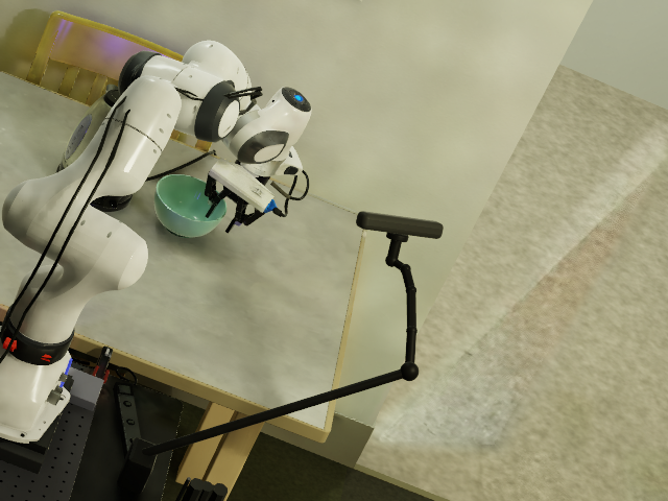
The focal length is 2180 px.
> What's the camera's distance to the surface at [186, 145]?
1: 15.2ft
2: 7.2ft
1
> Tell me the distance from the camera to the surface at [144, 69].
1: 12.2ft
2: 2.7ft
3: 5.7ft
1
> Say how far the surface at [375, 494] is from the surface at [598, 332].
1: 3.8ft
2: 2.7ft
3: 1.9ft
1
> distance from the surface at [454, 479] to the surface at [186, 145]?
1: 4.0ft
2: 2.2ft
1
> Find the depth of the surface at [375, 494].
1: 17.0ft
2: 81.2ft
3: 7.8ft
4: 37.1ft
1
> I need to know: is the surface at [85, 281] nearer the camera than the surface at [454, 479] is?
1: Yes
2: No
1
